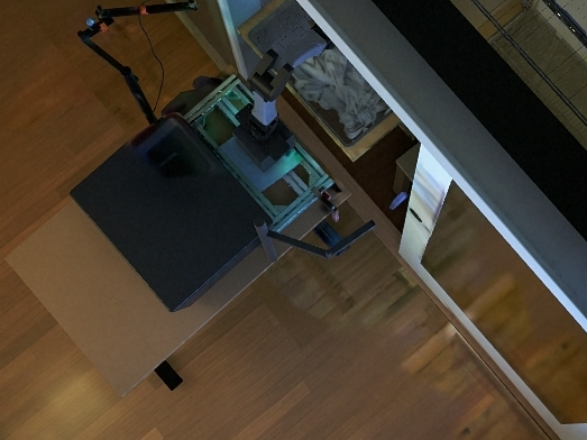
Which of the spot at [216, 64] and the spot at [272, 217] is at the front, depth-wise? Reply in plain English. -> Measured from the camera, the closer of the spot at [216, 64] and the spot at [272, 217] is the spot at [272, 217].
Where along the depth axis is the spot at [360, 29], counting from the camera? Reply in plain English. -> The z-distance from the camera to the spot at [360, 29] is 2.42m.
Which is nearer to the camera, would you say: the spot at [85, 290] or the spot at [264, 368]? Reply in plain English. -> Between the spot at [85, 290] and the spot at [264, 368], the one closer to the camera is the spot at [85, 290].
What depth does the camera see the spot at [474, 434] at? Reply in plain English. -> The camera sees the spot at [474, 434] at a depth of 4.42m.
